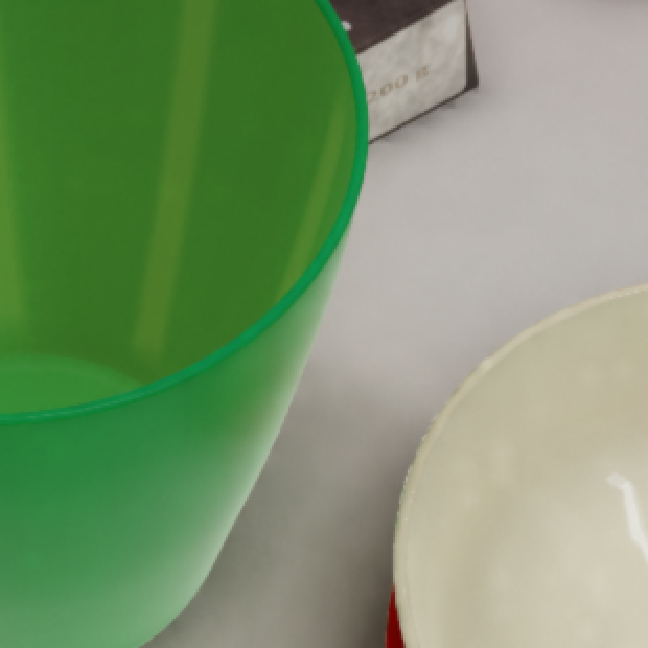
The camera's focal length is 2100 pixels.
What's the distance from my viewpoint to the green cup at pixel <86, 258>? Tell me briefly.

Around 275 millimetres.

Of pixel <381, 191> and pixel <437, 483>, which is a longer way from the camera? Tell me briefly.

Pixel <381, 191>.

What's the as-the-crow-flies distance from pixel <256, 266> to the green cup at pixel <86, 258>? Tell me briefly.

Straight line: 31 millimetres.

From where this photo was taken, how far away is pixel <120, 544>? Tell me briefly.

219 millimetres.

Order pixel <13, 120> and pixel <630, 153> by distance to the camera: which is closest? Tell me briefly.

pixel <13, 120>

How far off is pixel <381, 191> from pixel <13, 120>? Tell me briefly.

About 70 millimetres.

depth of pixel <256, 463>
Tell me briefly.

Pixel <256, 463> sits about 231 millimetres away.

